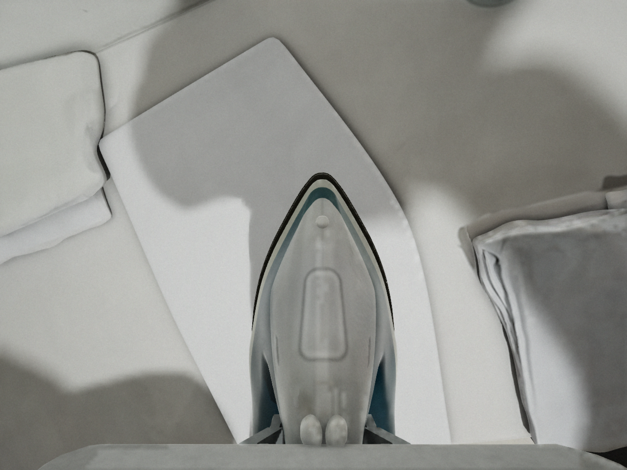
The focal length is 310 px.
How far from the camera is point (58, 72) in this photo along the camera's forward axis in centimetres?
36.6

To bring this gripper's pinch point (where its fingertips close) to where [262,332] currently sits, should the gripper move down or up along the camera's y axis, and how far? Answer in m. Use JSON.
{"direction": "up", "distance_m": 0.049}

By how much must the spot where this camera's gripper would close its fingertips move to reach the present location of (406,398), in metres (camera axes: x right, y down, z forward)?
(0.097, 0.075, 0.170)

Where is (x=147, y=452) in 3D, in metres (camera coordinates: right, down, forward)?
(-0.061, 0.079, 0.112)

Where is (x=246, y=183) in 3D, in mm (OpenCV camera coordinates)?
(-77, -59, 353)

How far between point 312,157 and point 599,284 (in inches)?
11.53

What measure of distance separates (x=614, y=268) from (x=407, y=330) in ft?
0.617

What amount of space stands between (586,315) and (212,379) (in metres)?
0.402

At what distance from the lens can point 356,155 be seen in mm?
327

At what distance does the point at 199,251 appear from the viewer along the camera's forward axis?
14.62 inches

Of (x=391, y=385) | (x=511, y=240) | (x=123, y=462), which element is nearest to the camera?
(x=123, y=462)

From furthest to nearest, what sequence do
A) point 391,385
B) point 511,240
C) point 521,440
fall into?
point 521,440 → point 511,240 → point 391,385

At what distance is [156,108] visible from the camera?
0.368 metres

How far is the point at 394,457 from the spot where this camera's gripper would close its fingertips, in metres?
0.068

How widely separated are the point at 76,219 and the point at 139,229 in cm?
9.6

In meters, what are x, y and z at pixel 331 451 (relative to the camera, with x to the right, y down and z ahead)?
(0.007, 0.079, 0.112)

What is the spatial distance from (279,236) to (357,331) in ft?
0.270

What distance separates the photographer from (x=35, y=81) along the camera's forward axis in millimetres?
365

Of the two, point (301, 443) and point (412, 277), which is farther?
point (412, 277)

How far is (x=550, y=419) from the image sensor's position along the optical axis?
0.971ft

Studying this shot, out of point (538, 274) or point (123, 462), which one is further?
point (538, 274)

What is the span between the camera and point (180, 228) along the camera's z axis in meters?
0.374

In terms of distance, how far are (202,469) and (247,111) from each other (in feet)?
1.078

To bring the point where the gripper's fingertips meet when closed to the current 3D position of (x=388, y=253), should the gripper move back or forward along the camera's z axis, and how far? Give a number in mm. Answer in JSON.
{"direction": "forward", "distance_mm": 161}

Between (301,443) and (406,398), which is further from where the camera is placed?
(406,398)

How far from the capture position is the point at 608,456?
1.358 ft

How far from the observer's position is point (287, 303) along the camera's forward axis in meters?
0.146
